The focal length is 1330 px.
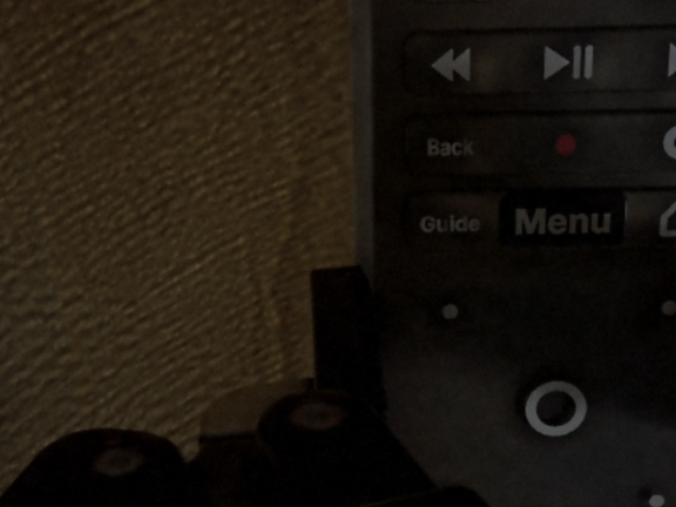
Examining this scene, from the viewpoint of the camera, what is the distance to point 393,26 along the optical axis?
0.147 meters

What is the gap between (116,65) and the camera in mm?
243

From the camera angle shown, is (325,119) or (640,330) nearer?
(640,330)

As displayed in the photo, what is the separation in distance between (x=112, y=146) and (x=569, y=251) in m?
0.122

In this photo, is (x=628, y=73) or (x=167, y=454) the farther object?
(x=628, y=73)

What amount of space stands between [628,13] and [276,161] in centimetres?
11.4

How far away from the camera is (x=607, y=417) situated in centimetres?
16.2

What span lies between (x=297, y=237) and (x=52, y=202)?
4.8 centimetres

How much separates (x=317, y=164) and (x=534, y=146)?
10.3cm

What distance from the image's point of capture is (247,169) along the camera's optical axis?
253 millimetres

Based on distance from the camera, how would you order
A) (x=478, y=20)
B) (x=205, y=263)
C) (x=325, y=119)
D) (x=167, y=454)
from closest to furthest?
1. (x=167, y=454)
2. (x=478, y=20)
3. (x=325, y=119)
4. (x=205, y=263)

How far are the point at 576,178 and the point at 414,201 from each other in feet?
0.061

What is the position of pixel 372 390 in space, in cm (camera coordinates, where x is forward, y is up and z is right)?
(13.5, -1.4, 0.4)

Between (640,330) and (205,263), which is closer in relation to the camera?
(640,330)

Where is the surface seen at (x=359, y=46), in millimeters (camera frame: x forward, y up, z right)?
(154, 24, 3)

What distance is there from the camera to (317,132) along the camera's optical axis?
24.7 centimetres

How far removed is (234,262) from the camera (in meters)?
0.266

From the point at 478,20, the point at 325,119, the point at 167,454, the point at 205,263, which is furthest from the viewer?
the point at 205,263

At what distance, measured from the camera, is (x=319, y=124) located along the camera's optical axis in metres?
0.246

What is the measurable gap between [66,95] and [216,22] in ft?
0.107

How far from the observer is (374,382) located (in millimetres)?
136

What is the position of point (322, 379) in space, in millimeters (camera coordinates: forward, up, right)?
(138, -13, -2)

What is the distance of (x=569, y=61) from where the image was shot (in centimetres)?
14.7
